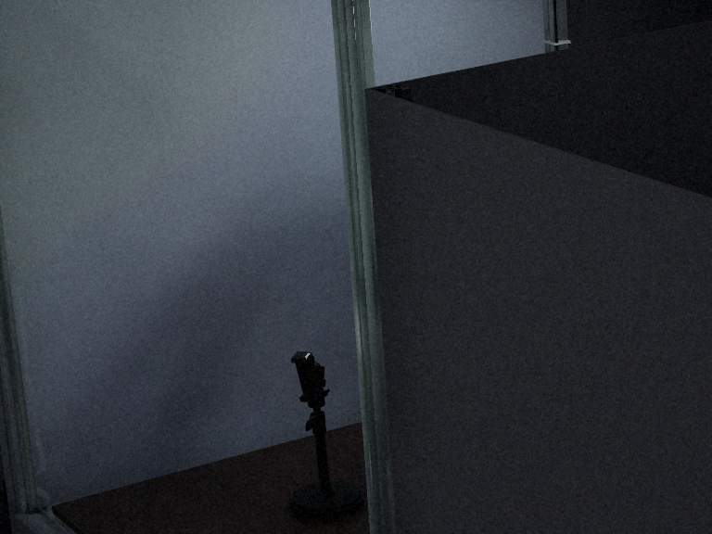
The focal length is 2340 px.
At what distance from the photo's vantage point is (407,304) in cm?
235.7

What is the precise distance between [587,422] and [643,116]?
0.523 m

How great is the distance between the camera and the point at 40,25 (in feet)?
11.631

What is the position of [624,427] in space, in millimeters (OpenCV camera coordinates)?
(234, 140, 2044)

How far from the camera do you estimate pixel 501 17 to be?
394.0 cm

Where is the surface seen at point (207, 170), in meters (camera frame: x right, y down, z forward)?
(-0.237, -0.155, 3.739)

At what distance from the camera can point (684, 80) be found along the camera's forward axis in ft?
8.293

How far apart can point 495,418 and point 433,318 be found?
5.13 inches

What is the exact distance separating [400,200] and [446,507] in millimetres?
317

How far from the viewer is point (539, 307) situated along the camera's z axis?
213.0cm

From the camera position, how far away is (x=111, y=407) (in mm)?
3754

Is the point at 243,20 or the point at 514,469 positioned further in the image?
the point at 243,20

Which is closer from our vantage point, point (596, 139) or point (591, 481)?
point (591, 481)

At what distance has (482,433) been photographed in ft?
7.461

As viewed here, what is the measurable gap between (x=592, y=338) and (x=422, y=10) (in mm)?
1870

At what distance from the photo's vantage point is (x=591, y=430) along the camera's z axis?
209.3 centimetres

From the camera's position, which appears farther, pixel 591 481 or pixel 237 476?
pixel 237 476

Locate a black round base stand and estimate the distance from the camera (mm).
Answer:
(341, 496), 3561 mm
